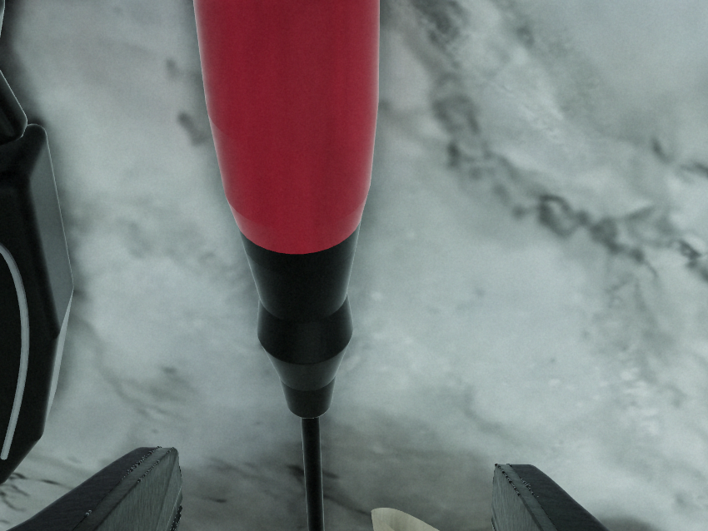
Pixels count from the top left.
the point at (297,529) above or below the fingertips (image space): Below.
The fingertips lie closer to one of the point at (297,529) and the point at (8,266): the point at (8,266).
